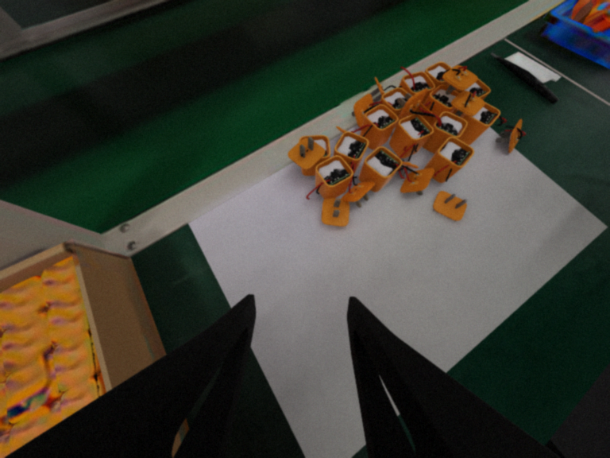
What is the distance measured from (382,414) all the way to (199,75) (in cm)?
45.2

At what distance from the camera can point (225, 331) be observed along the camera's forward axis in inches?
2.70

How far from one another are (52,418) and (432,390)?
0.22m

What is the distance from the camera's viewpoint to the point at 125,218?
0.25m

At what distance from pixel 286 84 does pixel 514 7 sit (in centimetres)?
48.4

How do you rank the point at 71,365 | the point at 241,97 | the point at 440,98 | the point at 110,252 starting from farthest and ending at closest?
the point at 241,97 → the point at 440,98 → the point at 110,252 → the point at 71,365

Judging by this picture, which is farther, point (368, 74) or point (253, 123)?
point (368, 74)

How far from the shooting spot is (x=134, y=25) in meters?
0.38

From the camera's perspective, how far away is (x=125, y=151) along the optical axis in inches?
11.19

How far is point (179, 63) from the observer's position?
344mm

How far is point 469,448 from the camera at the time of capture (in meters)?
0.04

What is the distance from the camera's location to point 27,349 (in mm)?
144

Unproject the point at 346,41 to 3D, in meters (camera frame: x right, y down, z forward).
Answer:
(0.073, -0.329, 0.365)

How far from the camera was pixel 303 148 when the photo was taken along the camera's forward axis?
0.679ft

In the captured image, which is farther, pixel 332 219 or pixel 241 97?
pixel 241 97

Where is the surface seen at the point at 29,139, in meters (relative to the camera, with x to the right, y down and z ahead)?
(-0.384, -0.125, 0.290)

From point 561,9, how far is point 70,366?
0.76m

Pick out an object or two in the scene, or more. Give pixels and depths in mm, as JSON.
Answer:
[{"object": "blue tray", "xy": [595, 50], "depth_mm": 319}, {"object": "open cardboard packing box", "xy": [101, 282], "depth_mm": 167}, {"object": "open orange adapter", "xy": [446, 127], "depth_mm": 241}]
